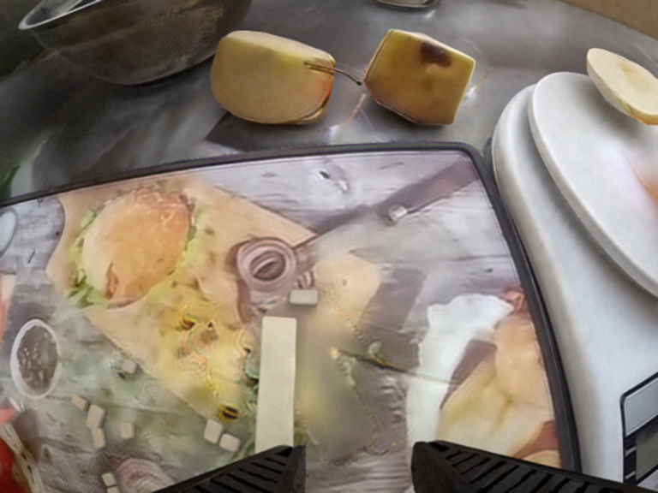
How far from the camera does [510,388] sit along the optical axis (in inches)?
3.98

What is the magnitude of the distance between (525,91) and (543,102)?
0.031 metres

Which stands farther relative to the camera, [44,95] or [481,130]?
[44,95]

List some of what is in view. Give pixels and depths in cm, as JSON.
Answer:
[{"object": "cut apple", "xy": [634, 94], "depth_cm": 10.9}, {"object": "yellow apple quarter", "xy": [241, 86], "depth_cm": 14.8}]

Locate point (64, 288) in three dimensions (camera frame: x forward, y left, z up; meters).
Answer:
(0.117, 0.116, -0.018)

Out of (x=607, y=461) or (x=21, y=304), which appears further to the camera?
(x=21, y=304)

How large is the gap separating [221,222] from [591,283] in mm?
147

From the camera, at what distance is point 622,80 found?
0.114 meters

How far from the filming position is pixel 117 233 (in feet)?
0.428

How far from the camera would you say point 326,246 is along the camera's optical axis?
0.128 meters

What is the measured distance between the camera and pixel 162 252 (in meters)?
0.126

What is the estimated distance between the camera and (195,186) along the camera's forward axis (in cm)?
14.2

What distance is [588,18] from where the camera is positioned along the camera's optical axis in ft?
1.040

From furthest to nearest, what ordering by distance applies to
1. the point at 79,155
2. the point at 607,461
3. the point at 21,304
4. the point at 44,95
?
the point at 44,95 → the point at 79,155 → the point at 21,304 → the point at 607,461

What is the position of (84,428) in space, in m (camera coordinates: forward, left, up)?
(0.091, 0.091, -0.068)

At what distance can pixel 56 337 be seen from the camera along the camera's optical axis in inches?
4.20

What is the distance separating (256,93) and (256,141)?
2.6cm

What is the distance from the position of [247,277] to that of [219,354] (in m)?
0.030
